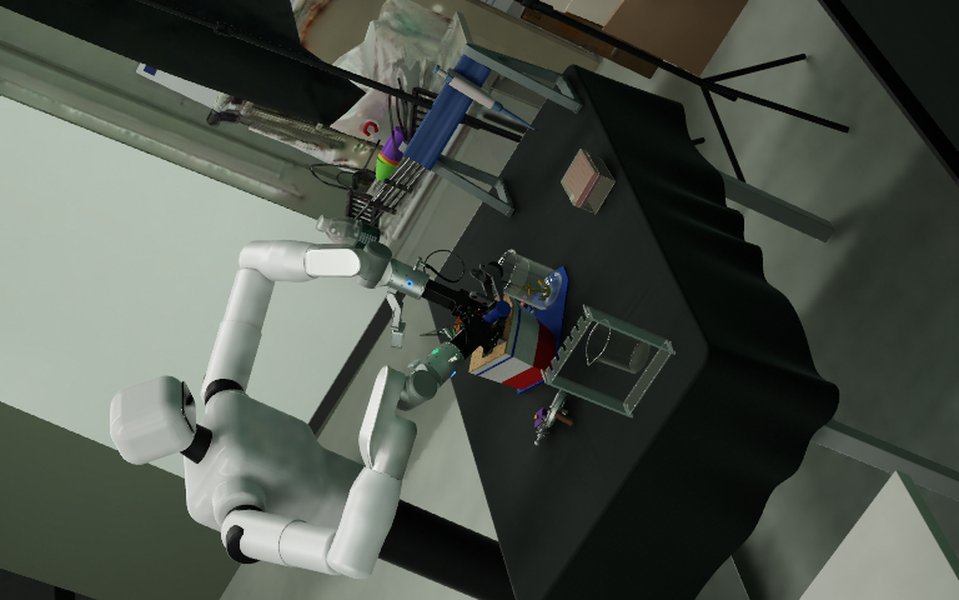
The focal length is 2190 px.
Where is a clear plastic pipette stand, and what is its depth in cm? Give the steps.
Position in the image: (621, 324)
Opposite edges: (591, 402), (625, 321)
Span in pixels = sqrt((625 - 591)^2 + (402 - 321)^2) = 88 px
Physical span ≈ 16.1 cm
Depth = focal length * physical span / span in pixels = 2190 * 16.1 / 88 = 400.7 cm
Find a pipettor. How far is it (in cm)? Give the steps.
Position in the image: (476, 93)
Opposite edges: (436, 66), (521, 123)
Span in pixels = sqrt((521 - 436)^2 + (123 - 66)^2) = 102 px
Physical span ≈ 21.5 cm
Depth = focal length * physical span / span in pixels = 2190 * 21.5 / 102 = 461.6 cm
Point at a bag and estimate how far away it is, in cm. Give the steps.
Position in the image: (433, 36)
Opposite edges: (381, 9), (446, 42)
Span in pixels = sqrt((446 - 381)^2 + (42 - 9)^2) = 73 px
Physical span ≈ 19.3 cm
Depth = focal length * physical span / span in pixels = 2190 * 19.3 / 73 = 579.0 cm
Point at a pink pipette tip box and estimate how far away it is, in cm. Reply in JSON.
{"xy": [580, 178], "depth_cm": 437.4}
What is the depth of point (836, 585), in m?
3.243
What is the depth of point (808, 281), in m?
5.042
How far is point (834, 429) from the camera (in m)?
3.979
